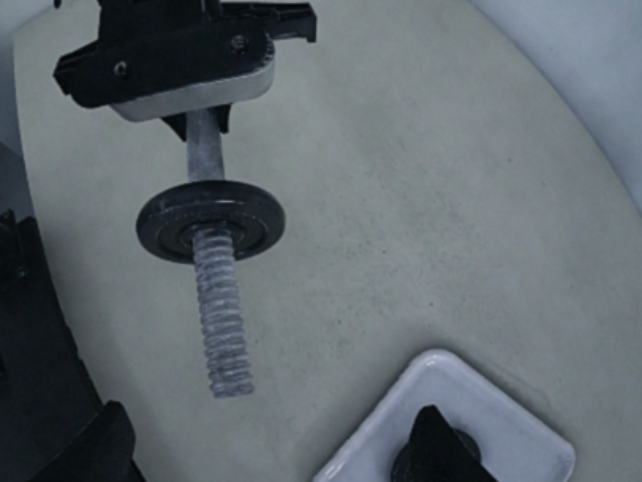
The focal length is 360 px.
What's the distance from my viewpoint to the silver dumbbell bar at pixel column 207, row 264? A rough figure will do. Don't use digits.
twenty centimetres
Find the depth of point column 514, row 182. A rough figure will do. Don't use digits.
thirty-nine centimetres
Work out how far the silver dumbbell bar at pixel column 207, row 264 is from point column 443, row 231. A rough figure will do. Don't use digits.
twenty-six centimetres
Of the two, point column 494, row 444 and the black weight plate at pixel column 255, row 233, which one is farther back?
point column 494, row 444
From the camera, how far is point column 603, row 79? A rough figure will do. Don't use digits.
thirty-five centimetres
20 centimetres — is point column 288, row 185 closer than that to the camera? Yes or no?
no
